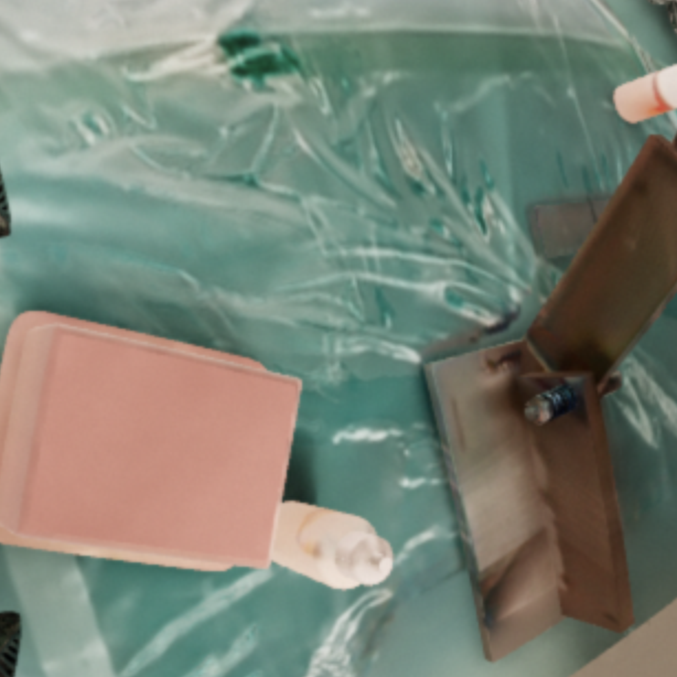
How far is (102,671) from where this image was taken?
1.067ft

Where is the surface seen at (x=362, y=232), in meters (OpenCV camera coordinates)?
(0.015, -0.063, 0.426)

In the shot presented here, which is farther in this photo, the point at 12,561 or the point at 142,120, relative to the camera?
the point at 142,120

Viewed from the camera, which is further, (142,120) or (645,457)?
(645,457)

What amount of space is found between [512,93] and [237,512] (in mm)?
374

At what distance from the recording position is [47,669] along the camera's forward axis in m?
0.312

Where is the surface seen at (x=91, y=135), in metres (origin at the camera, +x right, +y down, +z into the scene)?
(-0.125, -0.109, 0.352)

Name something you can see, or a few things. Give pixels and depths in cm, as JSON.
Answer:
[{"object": "pink container", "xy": [106, 488], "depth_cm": 25.8}, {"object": "brown angled metal bracket", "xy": [651, 243], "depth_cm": 36.9}]

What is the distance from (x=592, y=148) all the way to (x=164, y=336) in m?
0.372

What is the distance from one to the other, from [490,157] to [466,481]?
22.0 cm

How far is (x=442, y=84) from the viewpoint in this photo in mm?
470

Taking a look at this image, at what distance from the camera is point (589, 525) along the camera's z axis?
0.432 m

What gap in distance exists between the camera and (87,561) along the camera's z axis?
329 millimetres

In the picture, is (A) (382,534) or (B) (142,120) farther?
(A) (382,534)

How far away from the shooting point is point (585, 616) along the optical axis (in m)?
0.450

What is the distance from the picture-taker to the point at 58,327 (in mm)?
258

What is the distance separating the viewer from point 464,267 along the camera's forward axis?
0.462 metres

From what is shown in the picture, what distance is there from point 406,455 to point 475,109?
0.242 metres
